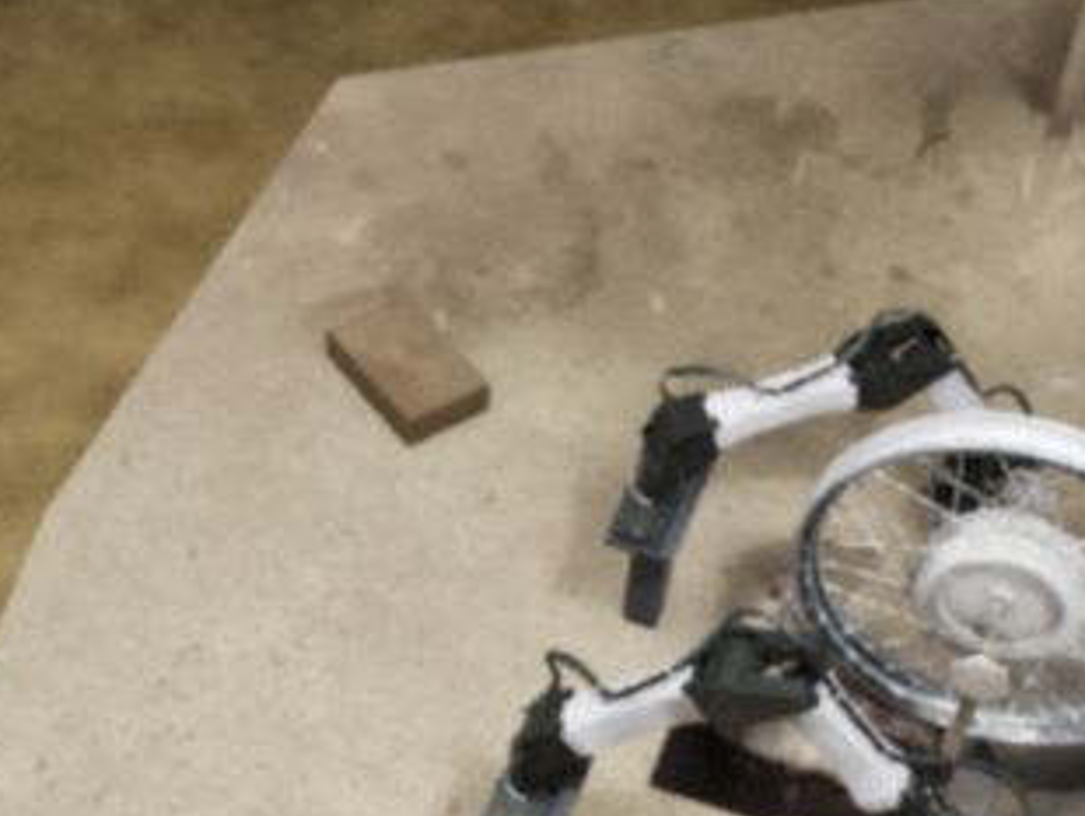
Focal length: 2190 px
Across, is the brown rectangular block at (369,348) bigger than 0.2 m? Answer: no
